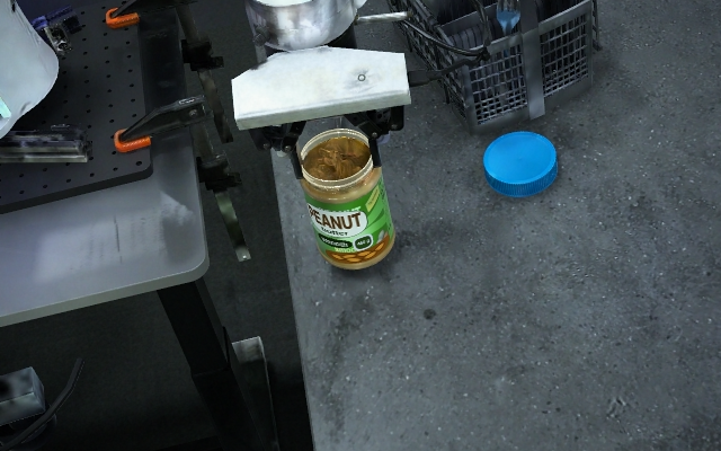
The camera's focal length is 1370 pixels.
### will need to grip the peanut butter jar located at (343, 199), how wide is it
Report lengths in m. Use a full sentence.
The physical width of the peanut butter jar located at (343, 199) comes out to 0.07 metres.

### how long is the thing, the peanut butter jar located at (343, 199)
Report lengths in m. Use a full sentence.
Lengthwise, the peanut butter jar located at (343, 199) comes in at around 0.13 metres.

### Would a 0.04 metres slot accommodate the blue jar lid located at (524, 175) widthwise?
no

